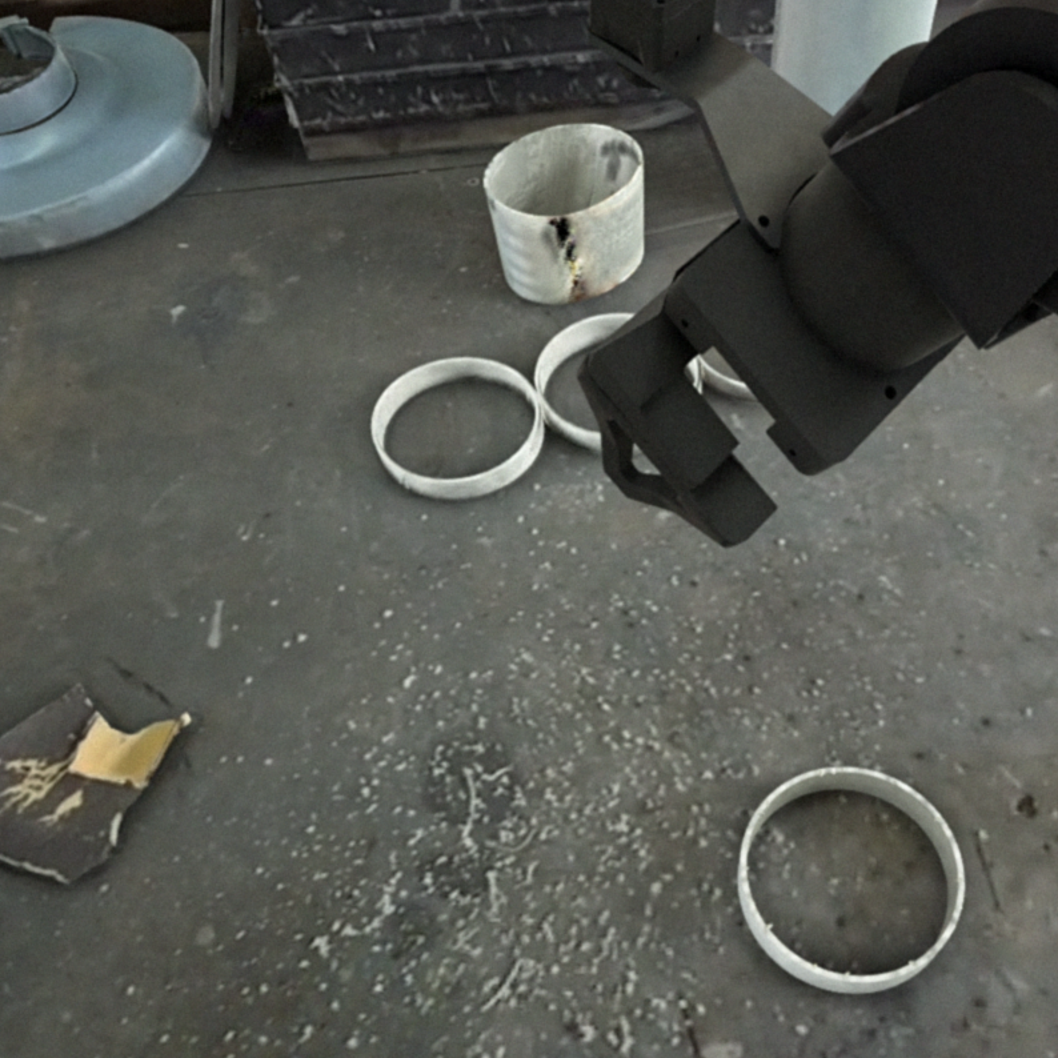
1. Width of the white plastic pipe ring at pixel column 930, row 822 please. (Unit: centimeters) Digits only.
7.5
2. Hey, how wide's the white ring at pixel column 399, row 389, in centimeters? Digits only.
7.6
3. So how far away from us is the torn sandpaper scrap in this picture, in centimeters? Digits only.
38.6
